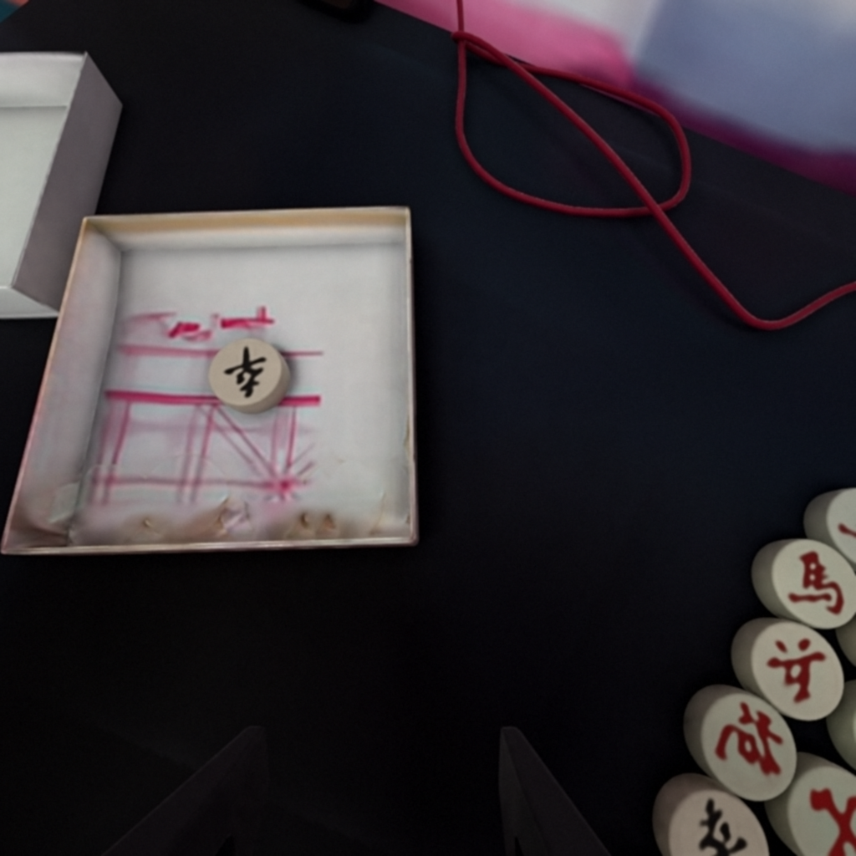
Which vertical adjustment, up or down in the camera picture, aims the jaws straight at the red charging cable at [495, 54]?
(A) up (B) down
A
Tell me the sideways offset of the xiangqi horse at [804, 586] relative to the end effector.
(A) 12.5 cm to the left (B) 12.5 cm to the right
B
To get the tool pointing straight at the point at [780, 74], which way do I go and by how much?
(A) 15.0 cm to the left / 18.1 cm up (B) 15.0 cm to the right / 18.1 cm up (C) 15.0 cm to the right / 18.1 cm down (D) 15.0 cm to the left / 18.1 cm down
B
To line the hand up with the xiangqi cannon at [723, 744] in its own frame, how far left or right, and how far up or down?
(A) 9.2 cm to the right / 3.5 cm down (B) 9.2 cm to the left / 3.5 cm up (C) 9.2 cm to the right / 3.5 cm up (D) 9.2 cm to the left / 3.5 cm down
A
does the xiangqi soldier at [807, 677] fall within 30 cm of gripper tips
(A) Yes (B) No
A
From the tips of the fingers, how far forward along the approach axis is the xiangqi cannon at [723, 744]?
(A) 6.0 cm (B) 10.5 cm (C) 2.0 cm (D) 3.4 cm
D
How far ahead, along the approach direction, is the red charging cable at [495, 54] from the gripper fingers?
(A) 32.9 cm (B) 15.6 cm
B
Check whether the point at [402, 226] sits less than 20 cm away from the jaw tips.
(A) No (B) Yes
B
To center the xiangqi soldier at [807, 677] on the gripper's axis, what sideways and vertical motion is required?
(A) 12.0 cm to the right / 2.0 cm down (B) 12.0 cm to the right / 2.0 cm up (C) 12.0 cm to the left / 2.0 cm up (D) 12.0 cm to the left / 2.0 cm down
A
